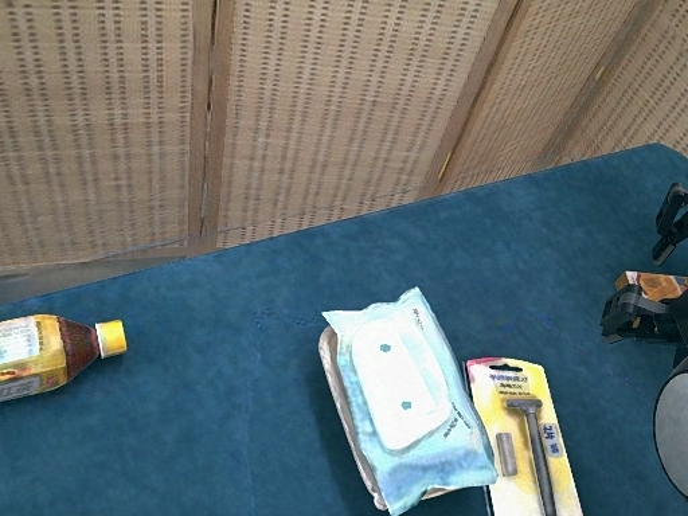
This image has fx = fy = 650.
1. Quick sanity check: the yellow capped drink bottle at x=32, y=370 more than 300 millimeters out from the camera?
Yes
2. How do the spot at pixel x=129, y=132 and the spot at pixel x=464, y=203 compare, which is closer to the camera?
Of the spot at pixel x=129, y=132 and the spot at pixel x=464, y=203, the one in front from the camera's view is the spot at pixel x=464, y=203.
3. Which one is less deep in the scene, the spot at pixel x=69, y=508 or the spot at pixel x=659, y=168?
The spot at pixel x=69, y=508 and the spot at pixel x=659, y=168 differ in depth, and the closer of them is the spot at pixel x=69, y=508.
4. The spot at pixel x=573, y=63 and the spot at pixel x=323, y=238: which is further from the camera?
Of the spot at pixel x=573, y=63 and the spot at pixel x=323, y=238, the camera is farther from the spot at pixel x=573, y=63.
5. Say the depth of the spot at pixel x=461, y=469. [millimeters]
By my estimate, the spot at pixel x=461, y=469 is 572 millimeters from the camera.
